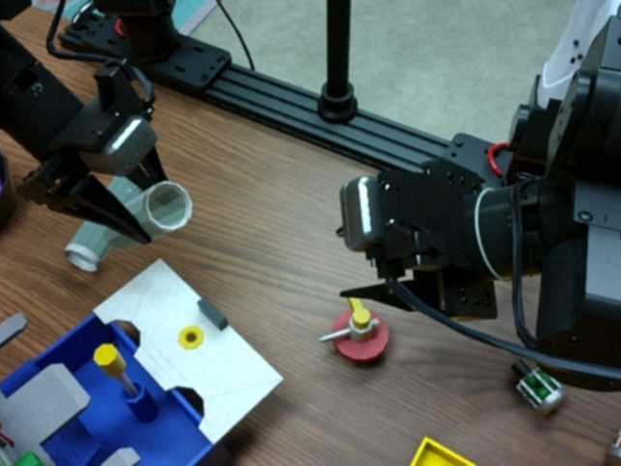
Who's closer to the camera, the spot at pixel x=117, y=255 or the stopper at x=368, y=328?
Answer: the stopper at x=368, y=328
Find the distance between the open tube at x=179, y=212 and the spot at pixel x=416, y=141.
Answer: 0.322 m
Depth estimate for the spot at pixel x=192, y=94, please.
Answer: 0.825 m
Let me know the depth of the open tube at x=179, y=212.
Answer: 0.541 m
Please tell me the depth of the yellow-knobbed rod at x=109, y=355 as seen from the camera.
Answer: 0.496 m
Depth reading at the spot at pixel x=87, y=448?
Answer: 0.522 m
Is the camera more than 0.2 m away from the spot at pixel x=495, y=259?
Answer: yes
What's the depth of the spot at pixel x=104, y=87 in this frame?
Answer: 0.448 m
